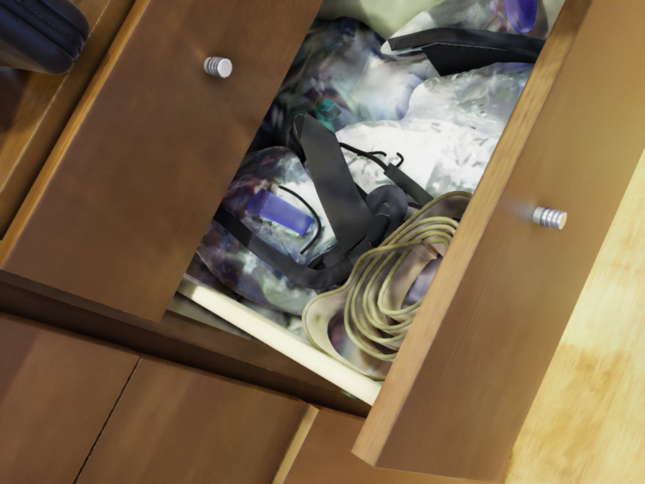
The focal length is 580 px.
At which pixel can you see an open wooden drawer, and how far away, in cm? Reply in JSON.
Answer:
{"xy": [469, 316], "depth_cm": 33.1}

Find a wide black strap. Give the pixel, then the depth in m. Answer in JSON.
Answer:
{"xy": [341, 196], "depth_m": 0.433}

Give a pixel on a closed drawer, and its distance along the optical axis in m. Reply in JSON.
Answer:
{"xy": [113, 244], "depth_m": 0.375}

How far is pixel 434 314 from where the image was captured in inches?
12.24

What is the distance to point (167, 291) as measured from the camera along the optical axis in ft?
1.369

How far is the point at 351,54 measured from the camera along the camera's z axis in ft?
1.735

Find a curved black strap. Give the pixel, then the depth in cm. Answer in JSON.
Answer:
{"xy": [276, 263], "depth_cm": 45.9}

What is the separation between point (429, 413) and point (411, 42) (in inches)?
10.97

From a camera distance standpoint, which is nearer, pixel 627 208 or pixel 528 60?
pixel 528 60

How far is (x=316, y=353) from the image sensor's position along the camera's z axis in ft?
1.199

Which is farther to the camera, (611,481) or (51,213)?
(611,481)

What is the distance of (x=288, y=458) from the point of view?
0.586 meters

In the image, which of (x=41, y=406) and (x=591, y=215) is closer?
(x=41, y=406)

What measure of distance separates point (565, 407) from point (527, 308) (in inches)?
33.54

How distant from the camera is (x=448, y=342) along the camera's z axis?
32.1cm

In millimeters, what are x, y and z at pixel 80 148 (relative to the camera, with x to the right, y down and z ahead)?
(-143, -55, 342)

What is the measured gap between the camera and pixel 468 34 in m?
0.420

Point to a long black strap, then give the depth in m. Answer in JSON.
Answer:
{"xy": [514, 45], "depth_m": 0.398}

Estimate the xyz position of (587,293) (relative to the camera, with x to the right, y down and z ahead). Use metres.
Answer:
(0.543, 0.105, 1.190)

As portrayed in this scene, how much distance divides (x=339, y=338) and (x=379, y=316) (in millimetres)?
43

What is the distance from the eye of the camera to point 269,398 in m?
0.543

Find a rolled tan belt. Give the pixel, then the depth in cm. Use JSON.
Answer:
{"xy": [392, 274], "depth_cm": 38.3}

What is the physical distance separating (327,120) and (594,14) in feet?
0.782
